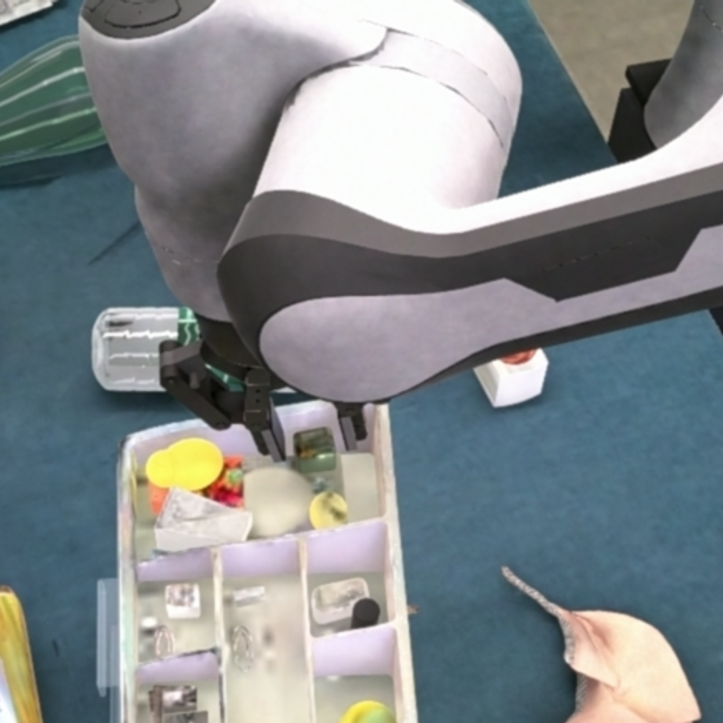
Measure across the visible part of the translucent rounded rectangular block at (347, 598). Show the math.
Physical size ≈ 3.3 cm
Opposite edges: (311, 607), (368, 594)
Apparent size = √((368 - 311)² + (607 - 594)²) = 58 px
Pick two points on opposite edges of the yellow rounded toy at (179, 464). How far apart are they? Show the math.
Physical size ≈ 4.3 cm
Opposite edges: (147, 464), (223, 464)
Apparent size = 223 - 147 = 76 px
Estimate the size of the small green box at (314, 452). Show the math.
Physical size ≈ 2.5 cm
Opposite edges: (312, 429), (317, 472)
Apparent size = √((317 - 312)² + (472 - 429)²) = 43 px
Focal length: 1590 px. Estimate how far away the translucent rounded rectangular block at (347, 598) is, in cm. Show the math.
Depth = focal length × physical size / apparent size = 1590 × 3.3 / 58 = 90.5 cm
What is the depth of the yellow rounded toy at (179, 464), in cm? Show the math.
Depth = focal length × physical size / apparent size = 1590 × 4.3 / 76 = 90.0 cm
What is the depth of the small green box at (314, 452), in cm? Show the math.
Depth = focal length × physical size / apparent size = 1590 × 2.5 / 43 = 92.4 cm
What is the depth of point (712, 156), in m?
0.540
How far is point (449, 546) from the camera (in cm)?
114.1
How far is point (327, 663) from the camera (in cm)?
86.1
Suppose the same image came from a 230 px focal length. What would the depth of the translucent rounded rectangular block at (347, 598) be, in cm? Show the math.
Depth = focal length × physical size / apparent size = 230 × 3.3 / 58 = 13.1 cm
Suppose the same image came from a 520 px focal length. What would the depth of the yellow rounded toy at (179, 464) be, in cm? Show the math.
Depth = focal length × physical size / apparent size = 520 × 4.3 / 76 = 29.4 cm
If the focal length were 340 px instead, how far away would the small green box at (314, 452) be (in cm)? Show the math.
Depth = focal length × physical size / apparent size = 340 × 2.5 / 43 = 19.8 cm
